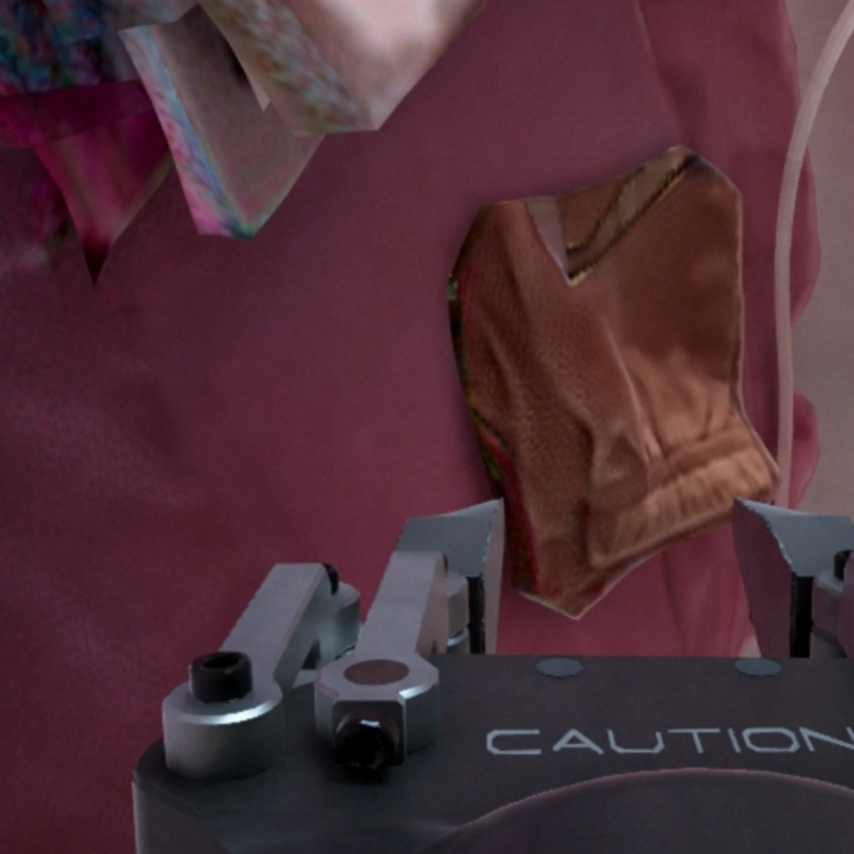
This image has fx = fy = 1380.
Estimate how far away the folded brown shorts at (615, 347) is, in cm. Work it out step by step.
Physical size ≈ 12.1 cm
Endpoints: (575, 188), (667, 547)
Size in the image = √((667 - 575)² + (547 - 188)²) = 371 px
Distance from the camera = focal length × physical size / size in the image = 1380 × 12.1 / 371 = 45.0 cm
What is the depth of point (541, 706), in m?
0.130
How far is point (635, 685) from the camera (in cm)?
13.5
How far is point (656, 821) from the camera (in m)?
0.084
